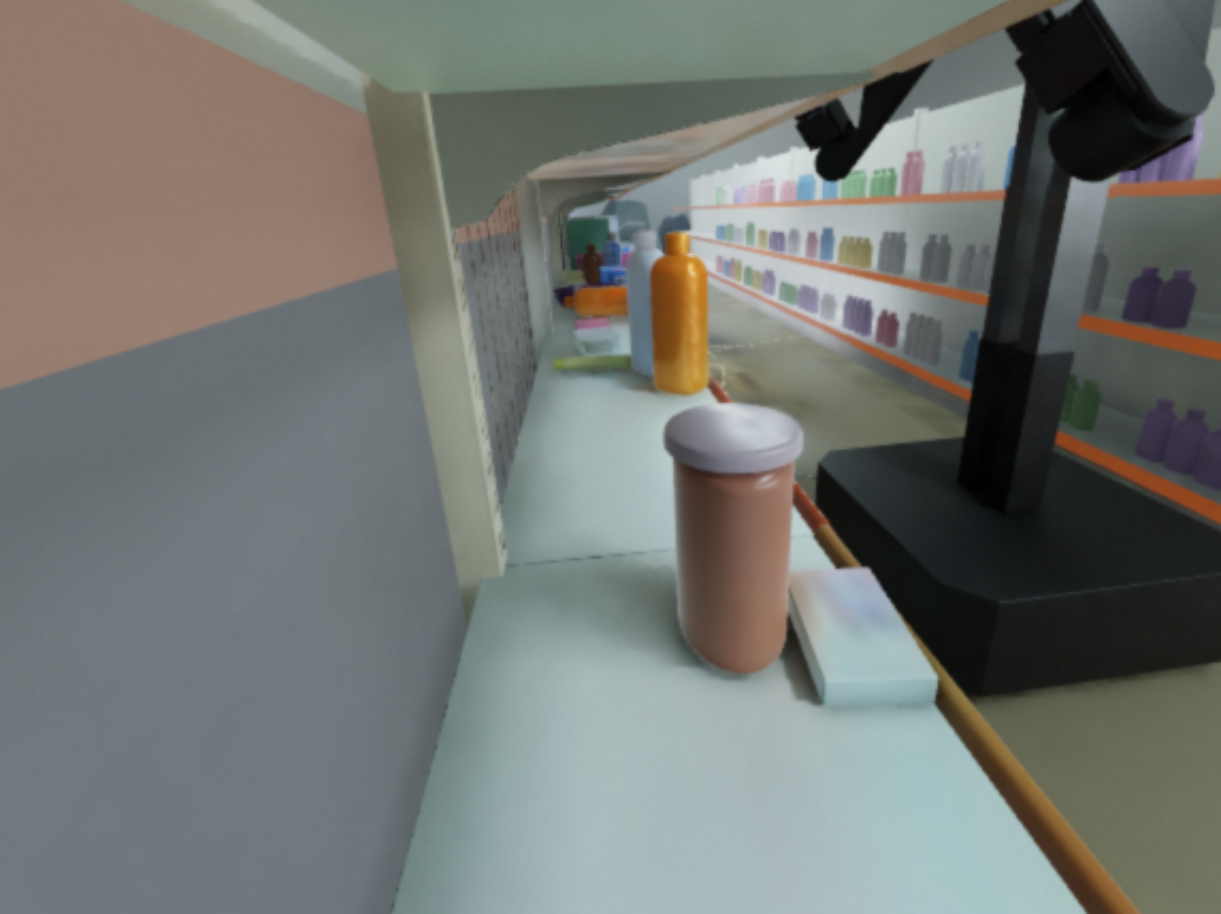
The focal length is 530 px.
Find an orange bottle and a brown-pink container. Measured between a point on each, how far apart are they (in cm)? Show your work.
Orange bottle: pixel (672, 314), depth ≈ 76.6 cm
Brown-pink container: pixel (710, 446), depth ≈ 28.9 cm
Offset across the image ≈ 14.3 cm
Depth offset = 76.6 - 28.9 = 47.7 cm
Straight-line distance = √(offset across the image² + depth offset²) = √(14.3² + 47.7²) = 49.8 cm
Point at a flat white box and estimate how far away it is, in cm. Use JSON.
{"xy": [855, 653], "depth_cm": 31.1}
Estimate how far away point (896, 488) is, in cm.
124.7
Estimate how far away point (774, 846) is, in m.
0.238
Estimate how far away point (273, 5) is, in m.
0.184
